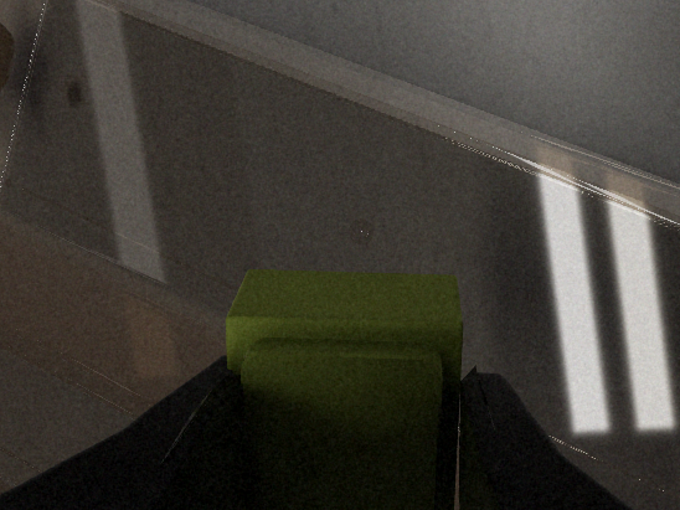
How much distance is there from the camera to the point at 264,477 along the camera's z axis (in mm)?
136

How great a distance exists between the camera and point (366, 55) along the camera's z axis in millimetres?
254

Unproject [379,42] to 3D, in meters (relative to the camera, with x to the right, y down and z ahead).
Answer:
(0.010, -0.054, 0.253)

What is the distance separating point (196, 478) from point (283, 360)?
1.04 inches

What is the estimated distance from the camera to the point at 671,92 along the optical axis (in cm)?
22.8

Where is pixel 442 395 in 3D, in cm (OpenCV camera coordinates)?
(1.4, 1.9, 13.5)

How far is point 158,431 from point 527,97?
15.6 cm

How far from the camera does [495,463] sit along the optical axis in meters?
0.10

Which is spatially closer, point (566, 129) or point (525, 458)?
point (525, 458)

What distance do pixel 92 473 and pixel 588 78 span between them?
0.565ft

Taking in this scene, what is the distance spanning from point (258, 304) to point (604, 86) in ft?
0.42

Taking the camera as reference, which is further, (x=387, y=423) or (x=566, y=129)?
(x=566, y=129)

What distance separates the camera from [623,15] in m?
0.23

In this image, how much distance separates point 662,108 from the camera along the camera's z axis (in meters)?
0.23

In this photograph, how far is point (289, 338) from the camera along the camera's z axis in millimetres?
134

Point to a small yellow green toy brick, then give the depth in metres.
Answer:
(361, 407), 0.132 metres

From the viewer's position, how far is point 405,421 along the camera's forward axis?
0.432 feet
